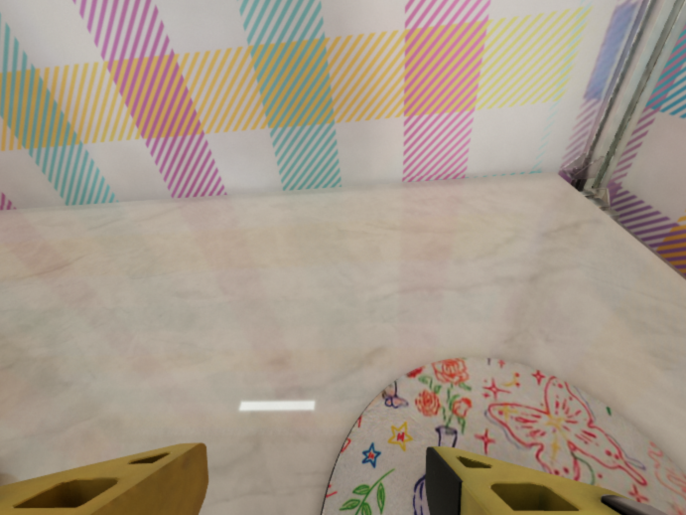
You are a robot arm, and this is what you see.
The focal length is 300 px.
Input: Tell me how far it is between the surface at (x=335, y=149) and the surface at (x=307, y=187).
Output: 7.0 cm.
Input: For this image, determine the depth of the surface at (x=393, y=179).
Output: 43.1 cm.
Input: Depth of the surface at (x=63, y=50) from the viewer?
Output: 35.9 cm.
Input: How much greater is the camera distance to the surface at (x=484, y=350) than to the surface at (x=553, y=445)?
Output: 4.8 cm.
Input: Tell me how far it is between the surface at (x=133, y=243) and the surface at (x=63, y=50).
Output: 23.6 cm.
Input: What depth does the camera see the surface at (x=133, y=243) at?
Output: 35.3 cm.
